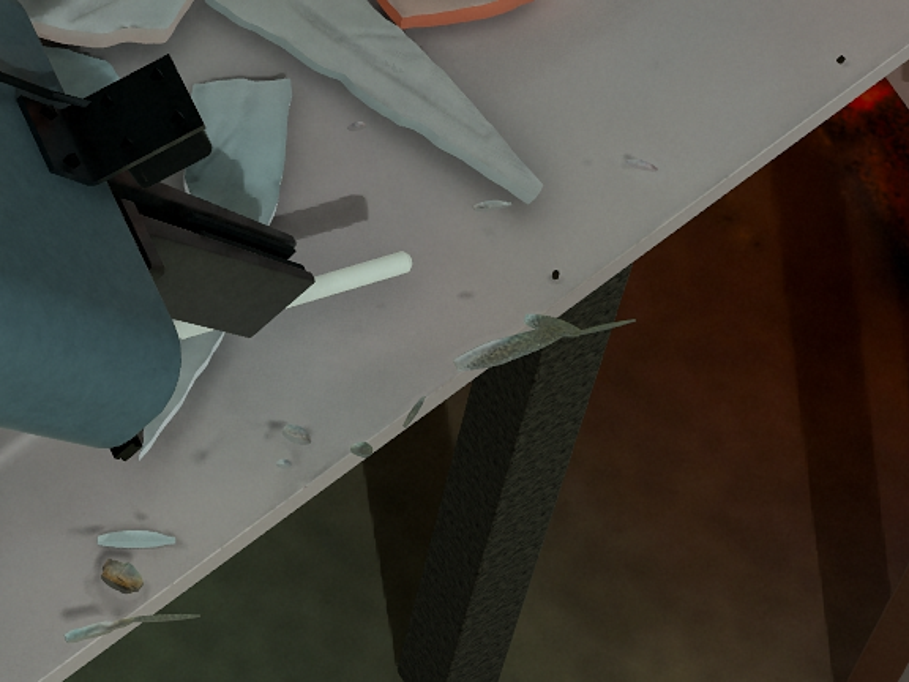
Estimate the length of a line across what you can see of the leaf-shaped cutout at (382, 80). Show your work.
Real size ~ 2.7 cm
Edges: (367, 105), (409, 38)
Size in pixels = sqrt((409 - 367)**2 + (105 - 38)**2) = 79 px
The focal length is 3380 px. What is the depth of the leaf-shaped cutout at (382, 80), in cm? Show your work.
Depth = focal length * real size / size in pixels = 3380 * 2.7 / 79 = 115.5 cm
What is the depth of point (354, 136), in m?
1.151
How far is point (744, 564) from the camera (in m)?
1.928
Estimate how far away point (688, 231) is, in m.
2.040
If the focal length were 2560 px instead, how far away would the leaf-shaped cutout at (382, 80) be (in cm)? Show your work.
Depth = focal length * real size / size in pixels = 2560 * 2.7 / 79 = 87.5 cm
